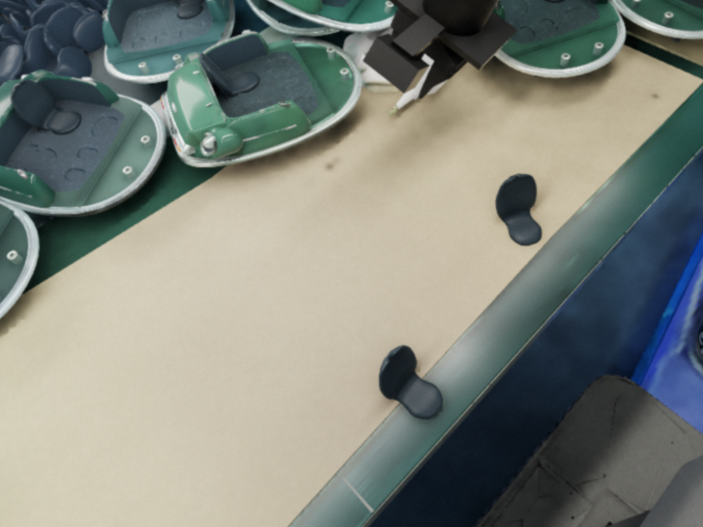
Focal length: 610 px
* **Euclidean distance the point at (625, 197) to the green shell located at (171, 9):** 52.5 centimeters
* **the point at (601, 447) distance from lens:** 88.8 centimeters
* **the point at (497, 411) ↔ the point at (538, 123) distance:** 72.7 centimeters
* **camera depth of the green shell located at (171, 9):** 67.9 centimeters
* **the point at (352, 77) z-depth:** 59.1 centimeters
